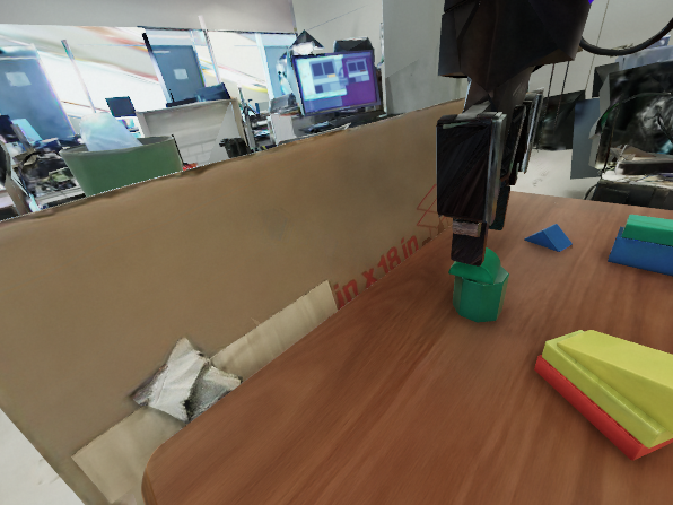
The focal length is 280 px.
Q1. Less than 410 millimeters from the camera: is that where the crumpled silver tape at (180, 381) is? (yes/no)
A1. Yes

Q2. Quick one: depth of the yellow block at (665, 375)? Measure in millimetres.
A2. That's 139 millimeters.

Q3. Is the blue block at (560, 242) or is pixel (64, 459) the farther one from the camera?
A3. I think the blue block at (560, 242).

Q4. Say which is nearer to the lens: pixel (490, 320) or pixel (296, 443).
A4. Going with pixel (296, 443).

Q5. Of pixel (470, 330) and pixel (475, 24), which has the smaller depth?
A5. Pixel (475, 24) is closer.

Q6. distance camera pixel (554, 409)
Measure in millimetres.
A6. The depth is 180 millimeters.

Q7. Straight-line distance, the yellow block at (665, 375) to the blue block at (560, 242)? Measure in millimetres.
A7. Best guess: 227 millimeters.

